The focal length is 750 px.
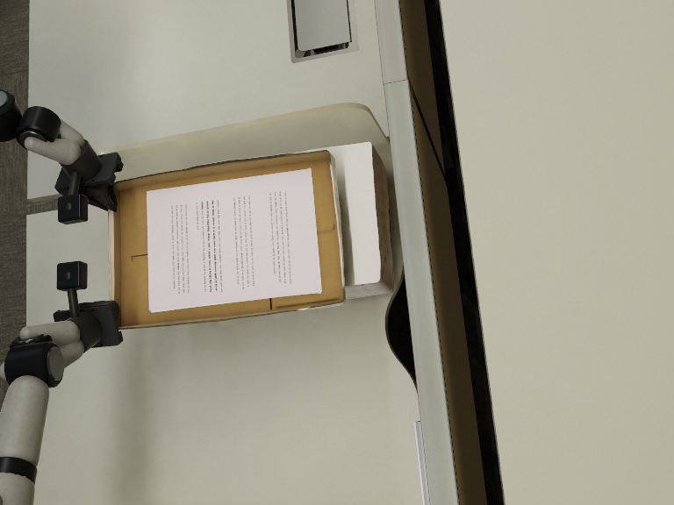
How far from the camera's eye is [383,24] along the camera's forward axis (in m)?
1.194

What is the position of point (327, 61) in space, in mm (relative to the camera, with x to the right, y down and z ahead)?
(-18, -381, 1496)

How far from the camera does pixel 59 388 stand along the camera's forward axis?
1.497 metres

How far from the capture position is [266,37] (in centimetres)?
154.2

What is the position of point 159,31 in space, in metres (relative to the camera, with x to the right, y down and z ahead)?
(-0.382, -0.476, 1.611)

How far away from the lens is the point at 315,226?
1.229 metres

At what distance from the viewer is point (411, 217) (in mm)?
1119

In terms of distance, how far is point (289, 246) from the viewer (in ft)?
4.040

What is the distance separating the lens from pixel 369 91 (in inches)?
57.52

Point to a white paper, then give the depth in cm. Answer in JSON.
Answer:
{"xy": [215, 263], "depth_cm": 125.5}

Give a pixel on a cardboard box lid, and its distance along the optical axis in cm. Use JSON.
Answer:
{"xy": [122, 238], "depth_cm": 130.3}

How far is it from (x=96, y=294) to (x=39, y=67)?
550mm

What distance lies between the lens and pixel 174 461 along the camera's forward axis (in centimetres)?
140.7

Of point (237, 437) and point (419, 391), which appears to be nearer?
point (419, 391)

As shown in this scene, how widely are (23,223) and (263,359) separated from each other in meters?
1.436

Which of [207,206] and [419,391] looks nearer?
[419,391]

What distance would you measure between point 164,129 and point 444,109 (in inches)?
37.17

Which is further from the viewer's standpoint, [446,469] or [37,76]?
[37,76]

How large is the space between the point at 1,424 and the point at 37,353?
10.4 centimetres
